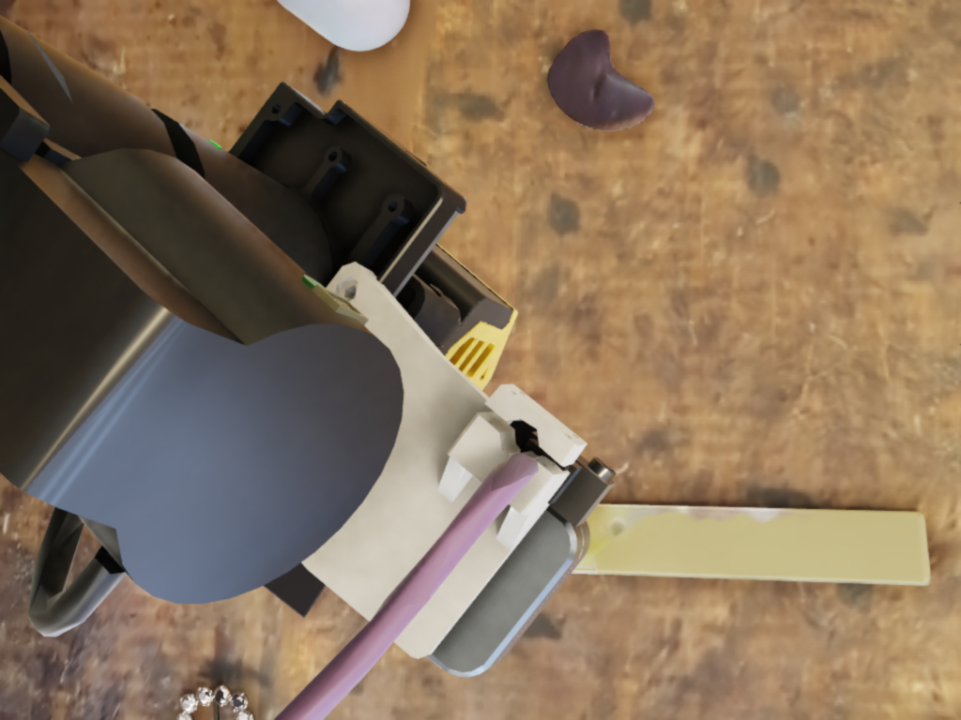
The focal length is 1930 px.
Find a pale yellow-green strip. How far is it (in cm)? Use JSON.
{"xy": [789, 535], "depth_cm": 51.9}
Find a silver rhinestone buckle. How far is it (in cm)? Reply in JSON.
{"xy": [221, 691], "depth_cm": 56.5}
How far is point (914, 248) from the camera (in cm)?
51.9
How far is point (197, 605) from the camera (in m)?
0.574
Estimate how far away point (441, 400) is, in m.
0.401
